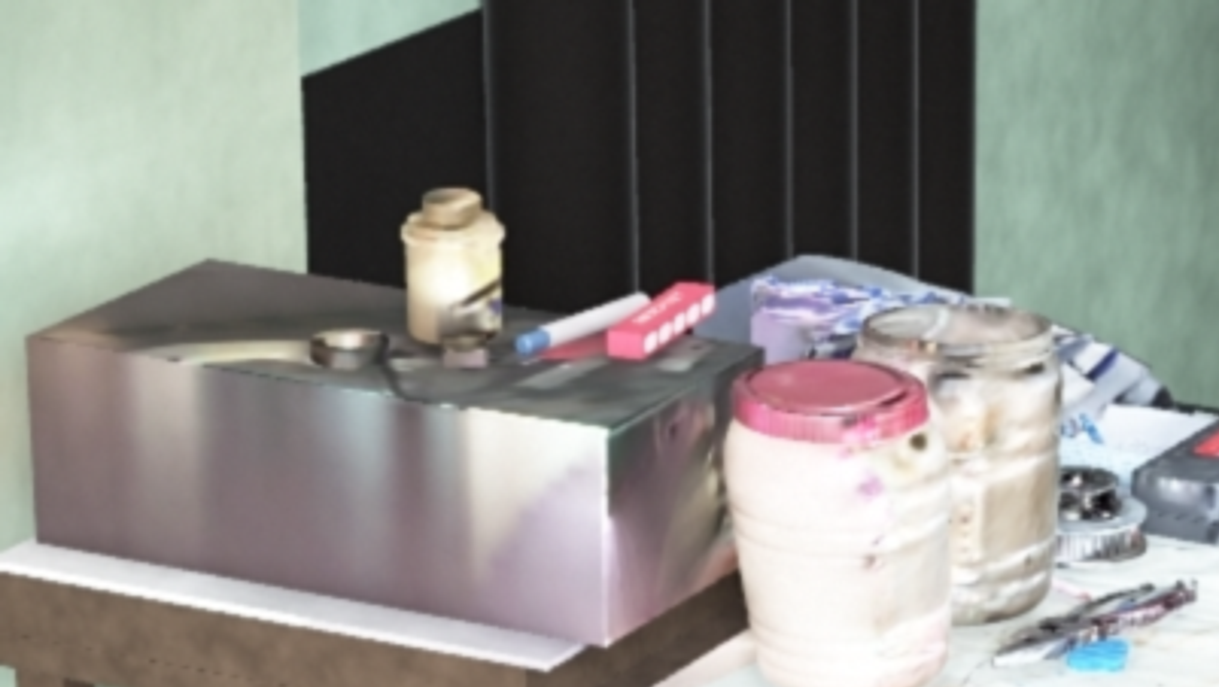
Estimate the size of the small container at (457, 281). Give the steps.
Real span ≈ 9.9 cm
Edge pixels: (452, 188), (452, 333)
Span in pixels = 333 - 188 = 145 px
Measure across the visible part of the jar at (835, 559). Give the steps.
Real span ≈ 14.3 cm
Edge pixels: (738, 559), (950, 559)
Span in pixels = 950 - 738 = 212 px
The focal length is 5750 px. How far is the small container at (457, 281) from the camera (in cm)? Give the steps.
Distance = focal length × real span / span in pixels = 5750 × 9.9 / 145 = 392.6 cm
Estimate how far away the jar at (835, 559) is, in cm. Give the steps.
Distance = focal length × real span / span in pixels = 5750 × 14.3 / 212 = 387.9 cm
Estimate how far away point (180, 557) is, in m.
3.955
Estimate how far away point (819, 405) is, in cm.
381.4
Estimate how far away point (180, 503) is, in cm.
393.9
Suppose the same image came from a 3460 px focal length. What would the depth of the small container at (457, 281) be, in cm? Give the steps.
Distance = focal length × real span / span in pixels = 3460 × 9.9 / 145 = 236.2 cm
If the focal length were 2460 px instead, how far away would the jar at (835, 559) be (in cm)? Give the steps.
Distance = focal length × real span / span in pixels = 2460 × 14.3 / 212 = 165.9 cm
